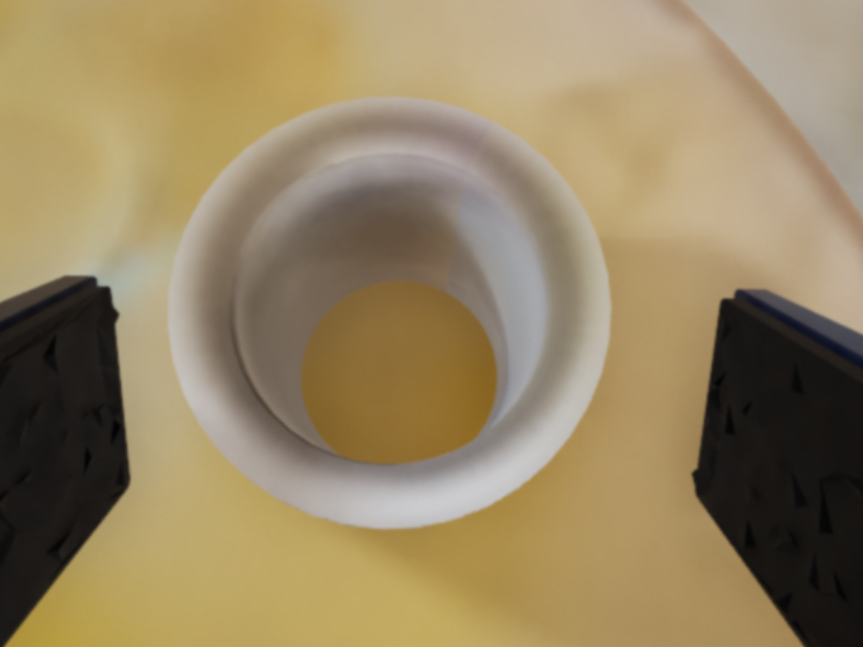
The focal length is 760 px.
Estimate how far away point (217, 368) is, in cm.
7.0
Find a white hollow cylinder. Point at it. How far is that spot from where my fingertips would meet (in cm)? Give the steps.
Where the fingertips would meet: pixel (415, 394), depth ~ 9.0 cm
White hollow cylinder: pixel (541, 247), depth ~ 7.3 cm
Forward = object depth - fingertip depth = 7.3 - 9.0 = -1.7 cm
Right of the fingertips ~ 1.2 cm
Down from the fingertips ~ -1.5 cm
Total distance = sqrt(forward**2 + right**2 + down**2) = sqrt((-1.7)**2 + 1.2**2 + (-1.5)**2) = 2.6 cm
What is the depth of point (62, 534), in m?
0.07
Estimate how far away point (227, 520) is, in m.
0.11
